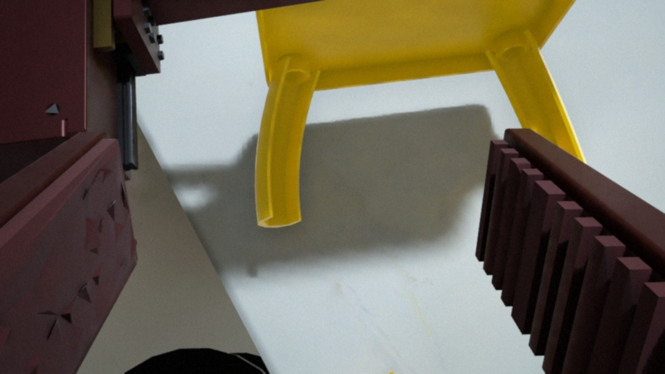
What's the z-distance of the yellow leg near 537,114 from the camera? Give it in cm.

30.2

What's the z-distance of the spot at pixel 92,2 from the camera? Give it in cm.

19.0

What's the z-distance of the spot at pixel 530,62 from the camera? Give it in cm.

29.5

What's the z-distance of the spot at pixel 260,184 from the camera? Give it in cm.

26.9

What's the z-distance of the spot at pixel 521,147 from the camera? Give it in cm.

7.4

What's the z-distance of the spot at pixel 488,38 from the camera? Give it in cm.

29.3

